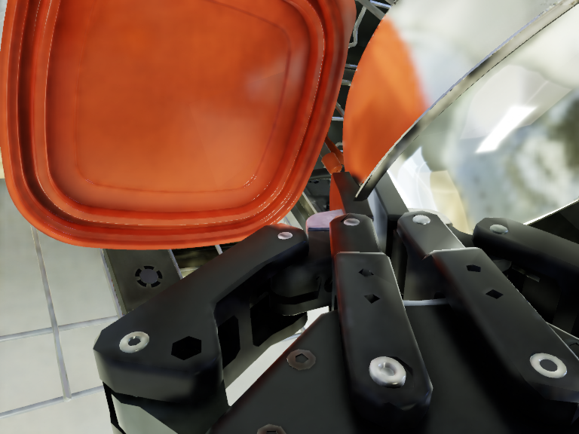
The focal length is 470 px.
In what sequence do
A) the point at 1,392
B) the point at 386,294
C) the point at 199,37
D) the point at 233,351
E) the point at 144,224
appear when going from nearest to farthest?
1. the point at 386,294
2. the point at 233,351
3. the point at 199,37
4. the point at 144,224
5. the point at 1,392

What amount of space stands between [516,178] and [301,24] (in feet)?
0.480

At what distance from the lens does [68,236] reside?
248 mm

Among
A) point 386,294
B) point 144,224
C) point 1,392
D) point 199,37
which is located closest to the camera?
point 386,294

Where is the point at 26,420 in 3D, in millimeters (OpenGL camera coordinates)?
(-207, -160, -374)

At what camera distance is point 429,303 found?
3.95 inches

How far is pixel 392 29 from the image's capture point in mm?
141

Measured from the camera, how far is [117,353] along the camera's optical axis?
8.4 centimetres

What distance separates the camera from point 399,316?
85 mm

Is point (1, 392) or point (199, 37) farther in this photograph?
point (1, 392)

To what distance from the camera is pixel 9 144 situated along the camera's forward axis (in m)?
0.214

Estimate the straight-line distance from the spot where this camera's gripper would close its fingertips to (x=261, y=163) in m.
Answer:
0.137

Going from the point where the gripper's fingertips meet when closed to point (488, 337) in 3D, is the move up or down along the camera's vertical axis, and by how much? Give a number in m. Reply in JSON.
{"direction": "down", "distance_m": 0.028}

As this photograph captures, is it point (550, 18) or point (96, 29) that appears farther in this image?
point (96, 29)

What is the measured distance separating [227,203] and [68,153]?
3.90 inches

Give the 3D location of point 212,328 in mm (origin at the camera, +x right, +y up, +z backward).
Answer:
(-15, -21, -90)

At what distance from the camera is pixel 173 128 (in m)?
0.260

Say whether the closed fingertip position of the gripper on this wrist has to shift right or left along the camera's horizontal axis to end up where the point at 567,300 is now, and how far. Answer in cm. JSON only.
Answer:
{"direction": "right", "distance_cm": 4.0}

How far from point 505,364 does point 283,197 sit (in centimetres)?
24.6

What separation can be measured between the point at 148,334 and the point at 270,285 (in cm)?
4.9

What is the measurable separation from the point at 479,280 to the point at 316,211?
1.249 feet

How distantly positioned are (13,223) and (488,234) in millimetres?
512

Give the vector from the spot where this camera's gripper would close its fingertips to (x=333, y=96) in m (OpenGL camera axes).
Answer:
(0.002, 0.066, -0.117)

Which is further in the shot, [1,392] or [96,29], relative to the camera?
[1,392]

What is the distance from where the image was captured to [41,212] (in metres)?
0.238

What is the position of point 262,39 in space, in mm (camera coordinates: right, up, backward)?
(-15, 97, -260)

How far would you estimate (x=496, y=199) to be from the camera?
0.855ft
